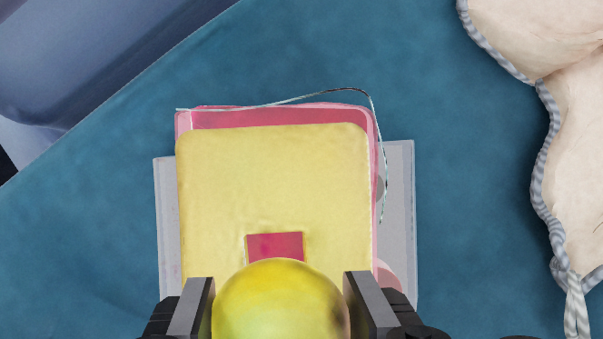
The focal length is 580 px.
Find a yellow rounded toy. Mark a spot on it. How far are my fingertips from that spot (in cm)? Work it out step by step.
Where the fingertips would meet: at (280, 317), depth ≈ 15.0 cm
Yellow rounded toy: at (291, 315), depth ≈ 13.3 cm
Ahead = object depth − fingertip depth = 13.3 − 15.0 = -1.7 cm
Right of the fingertips ≈ 0.2 cm
Down from the fingertips ≈ -0.4 cm
Distance = √(ahead² + right² + down²) = √((-1.7)² + 0.2² + (-0.4)²) = 1.8 cm
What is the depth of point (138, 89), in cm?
29.4
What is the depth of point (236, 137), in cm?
21.4
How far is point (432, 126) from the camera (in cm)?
29.2
